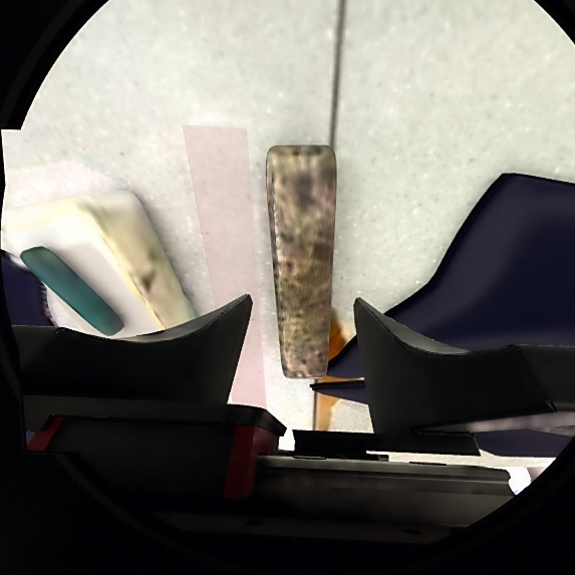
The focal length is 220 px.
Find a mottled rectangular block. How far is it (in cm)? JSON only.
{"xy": [292, 169], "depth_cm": 14.5}
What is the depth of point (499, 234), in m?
0.19
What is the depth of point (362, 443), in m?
0.07
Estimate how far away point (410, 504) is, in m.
0.03
